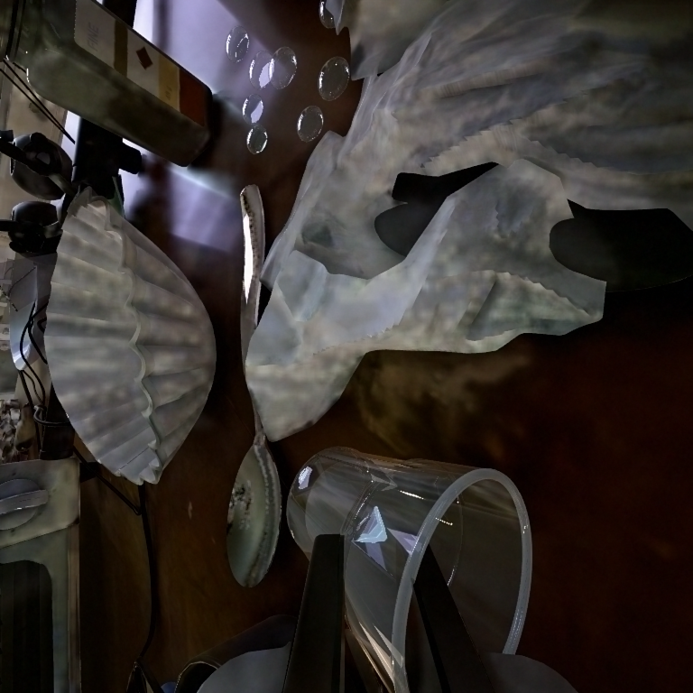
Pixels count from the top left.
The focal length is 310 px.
If I'm the end effector, what's the offset to the white fluted bowl seen at [104, 346] from my fingertips? Roughly is fine. Use a full sentence. -> Your fingertips get to the white fluted bowl seen at [104, 346] if you move the hand 18 cm to the left, 6 cm up and 14 cm forward.
Tell me whether the black cable seen at [152, 569] sits left of the fingers. Reply YES or NO. -> YES
Do you need to move left to be aligned with the metal spoon seen at [249, 565]? Reply YES or NO. -> YES
How far into the scene is the metal spoon seen at [249, 565], counting from the camera? Roughly is fine. Use a full sentence. -> Seen from the camera, the metal spoon seen at [249, 565] lies at a depth of 15 cm.
9 cm forward along the gripper axis — would that still leave it short of the black cable seen at [152, 569]? Reply YES or NO. -> YES
